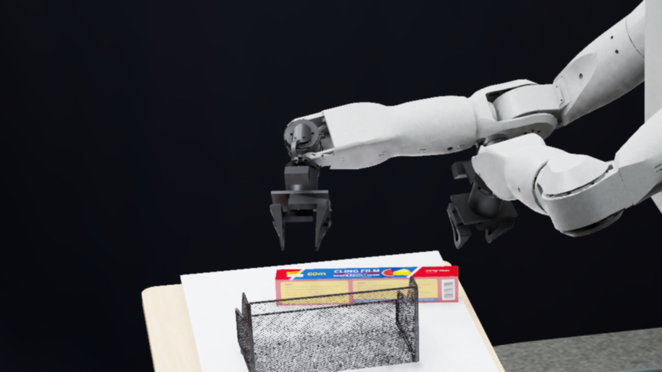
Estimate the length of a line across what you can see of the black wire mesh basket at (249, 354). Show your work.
Actual size ≈ 32.4 cm
Opposite edges: (237, 337), (418, 319)
Size in pixels = √((418 − 237)² + (337 − 319)²) = 182 px
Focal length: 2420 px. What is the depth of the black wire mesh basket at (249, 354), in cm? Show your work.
Distance from the camera = focal length × actual size / size in pixels = 2420 × 32.4 / 182 = 430.8 cm
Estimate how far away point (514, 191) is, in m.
3.872
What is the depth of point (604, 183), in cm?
362.6
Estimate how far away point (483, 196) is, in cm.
412.9
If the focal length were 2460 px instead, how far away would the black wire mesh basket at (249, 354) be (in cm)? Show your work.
Distance from the camera = focal length × actual size / size in pixels = 2460 × 32.4 / 182 = 437.9 cm
